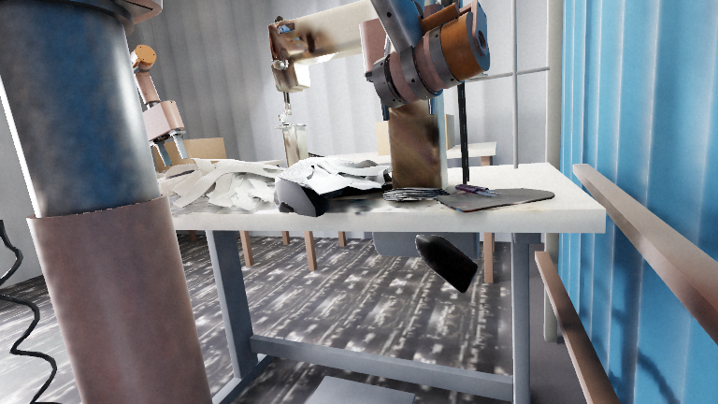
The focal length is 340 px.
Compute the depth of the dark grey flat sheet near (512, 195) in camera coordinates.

22.9 inches.

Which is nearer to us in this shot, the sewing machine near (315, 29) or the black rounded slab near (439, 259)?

The black rounded slab.

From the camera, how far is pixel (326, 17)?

28.3 inches.

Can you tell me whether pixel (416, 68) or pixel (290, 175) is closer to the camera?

Pixel (416, 68).

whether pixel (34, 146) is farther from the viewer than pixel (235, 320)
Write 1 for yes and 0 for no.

0

